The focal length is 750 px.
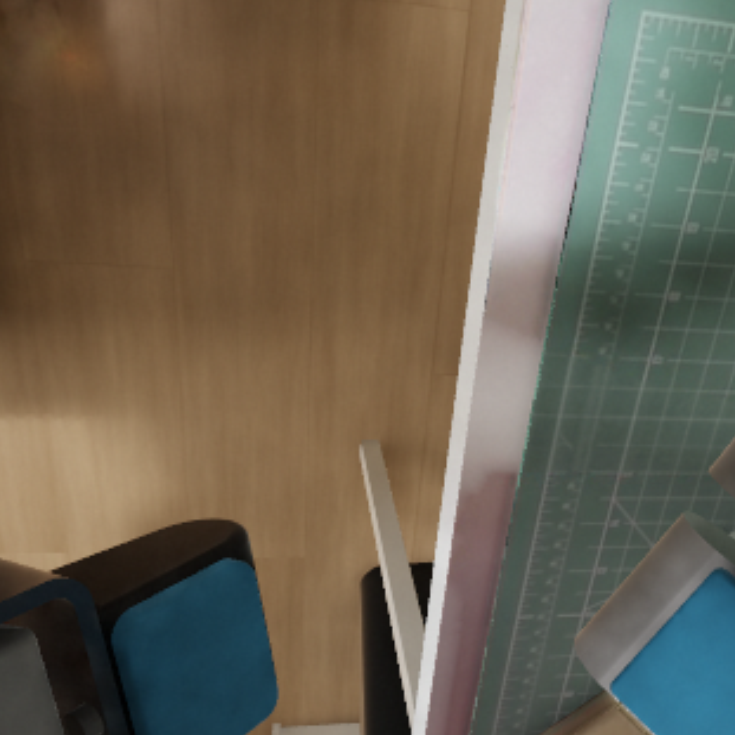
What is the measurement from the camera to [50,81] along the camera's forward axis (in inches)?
39.10

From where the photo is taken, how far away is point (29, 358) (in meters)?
1.114

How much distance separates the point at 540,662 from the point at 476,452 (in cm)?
12.4

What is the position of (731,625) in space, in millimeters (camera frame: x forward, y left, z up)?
(83, -44, -32)

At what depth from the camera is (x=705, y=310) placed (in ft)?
0.932

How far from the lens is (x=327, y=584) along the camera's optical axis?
1308 mm

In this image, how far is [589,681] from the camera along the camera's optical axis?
352mm

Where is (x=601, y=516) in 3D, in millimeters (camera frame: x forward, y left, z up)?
(315, -105, -69)

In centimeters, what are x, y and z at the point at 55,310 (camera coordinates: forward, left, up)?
(109.3, 42.3, 6.3)

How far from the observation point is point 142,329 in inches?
43.81

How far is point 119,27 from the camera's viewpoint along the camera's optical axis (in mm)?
978

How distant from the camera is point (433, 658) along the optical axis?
34.3 centimetres

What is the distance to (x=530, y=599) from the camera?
32.9 cm
